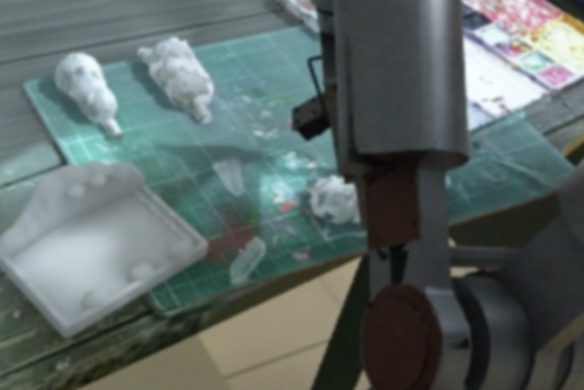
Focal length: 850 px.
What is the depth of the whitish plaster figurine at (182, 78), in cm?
81.1
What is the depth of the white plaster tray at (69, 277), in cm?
67.4
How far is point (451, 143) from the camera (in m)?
0.46
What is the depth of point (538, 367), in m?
0.47
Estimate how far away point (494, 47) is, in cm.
92.7
